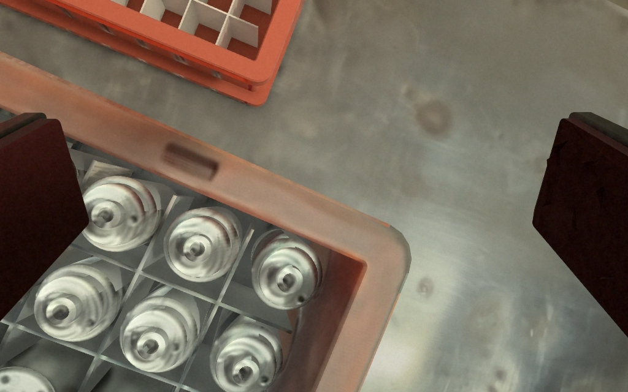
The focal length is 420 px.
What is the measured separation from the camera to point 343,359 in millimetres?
177

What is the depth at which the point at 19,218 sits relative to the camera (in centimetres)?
6.3

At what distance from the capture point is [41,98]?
0.161 m

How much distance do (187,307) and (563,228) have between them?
19.3cm

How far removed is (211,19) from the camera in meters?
0.507

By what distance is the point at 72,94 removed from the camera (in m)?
0.163

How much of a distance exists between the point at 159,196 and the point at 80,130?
76mm

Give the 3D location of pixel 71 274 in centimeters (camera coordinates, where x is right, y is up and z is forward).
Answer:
(-11.9, -3.8, 20.7)

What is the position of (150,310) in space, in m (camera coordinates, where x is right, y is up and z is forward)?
(-0.081, -0.057, 0.209)

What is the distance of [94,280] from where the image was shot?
0.209 m

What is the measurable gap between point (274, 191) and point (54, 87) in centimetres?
9.3

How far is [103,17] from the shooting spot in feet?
1.301

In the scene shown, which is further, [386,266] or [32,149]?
[386,266]

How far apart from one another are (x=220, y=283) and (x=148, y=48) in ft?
1.173

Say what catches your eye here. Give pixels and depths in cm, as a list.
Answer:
- silver metal cylinder (199, 244): 20.9 cm

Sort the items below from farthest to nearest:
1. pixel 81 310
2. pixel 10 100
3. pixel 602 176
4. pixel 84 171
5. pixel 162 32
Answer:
1. pixel 162 32
2. pixel 84 171
3. pixel 81 310
4. pixel 10 100
5. pixel 602 176

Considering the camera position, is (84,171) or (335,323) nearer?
(335,323)

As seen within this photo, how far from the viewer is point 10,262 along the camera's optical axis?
0.199 ft
